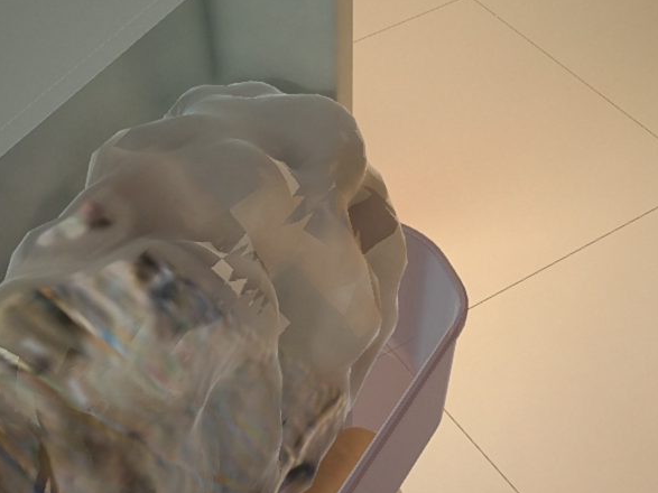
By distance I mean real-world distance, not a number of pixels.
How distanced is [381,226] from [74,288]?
0.488ft

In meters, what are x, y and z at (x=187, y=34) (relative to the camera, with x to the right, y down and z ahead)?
(-0.061, -0.091, 0.477)

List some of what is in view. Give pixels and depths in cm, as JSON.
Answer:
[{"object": "translucent bag", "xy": [177, 377], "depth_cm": 35.6}]

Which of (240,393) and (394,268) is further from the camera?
(394,268)

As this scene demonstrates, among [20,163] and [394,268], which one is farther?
[394,268]

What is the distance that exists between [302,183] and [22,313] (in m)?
0.124

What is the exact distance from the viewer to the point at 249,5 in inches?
18.49

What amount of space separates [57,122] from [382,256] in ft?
0.465

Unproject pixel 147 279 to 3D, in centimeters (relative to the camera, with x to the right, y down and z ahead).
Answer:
(-5.9, 1.1, 35.9)

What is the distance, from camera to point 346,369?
449mm

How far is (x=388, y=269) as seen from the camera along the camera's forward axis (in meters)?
0.465

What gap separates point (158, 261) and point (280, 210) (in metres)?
0.063

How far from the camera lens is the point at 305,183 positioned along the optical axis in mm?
424

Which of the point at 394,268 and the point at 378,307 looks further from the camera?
the point at 394,268

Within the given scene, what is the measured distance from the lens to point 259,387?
39.7 cm

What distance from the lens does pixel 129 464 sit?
357 millimetres

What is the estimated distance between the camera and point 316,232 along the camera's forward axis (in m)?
0.419

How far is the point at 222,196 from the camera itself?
0.402 m
